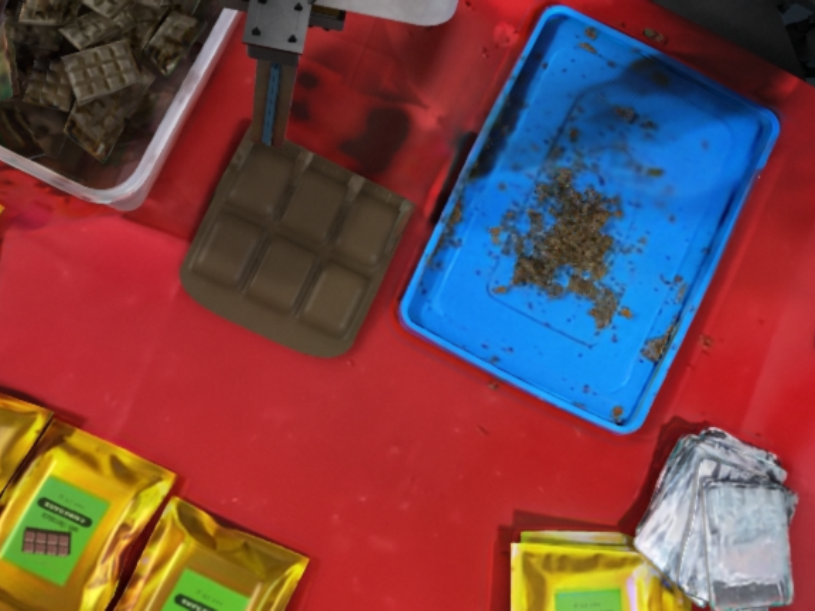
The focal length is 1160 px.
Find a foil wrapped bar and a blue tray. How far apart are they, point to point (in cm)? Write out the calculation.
Foil wrapped bar: at (661, 529), depth: about 67.1 cm
Blue tray: at (695, 142), depth: about 72.8 cm
Difference across the image: about 23.4 cm
Depth difference = 72.8 - 67.1 = 5.7 cm
Distance = sqrt(difference across the image^2 + depth difference^2) = sqrt(23.4^2 + 5.7^2) = 24.1 cm
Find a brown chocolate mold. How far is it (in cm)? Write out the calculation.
Position in the image: (268, 221)
Opposite edges: (252, 332), (333, 162)
Size in pixels = sqrt((333 - 252)^2 + (332 - 162)^2) = 188 px
Actual size: about 11.2 cm
Distance from the camera = focal length * actual size / size in pixels = 1160 * 11.2 / 188 = 69.1 cm
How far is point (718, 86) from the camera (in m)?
0.728
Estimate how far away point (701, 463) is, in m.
0.674
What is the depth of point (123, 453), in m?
0.660
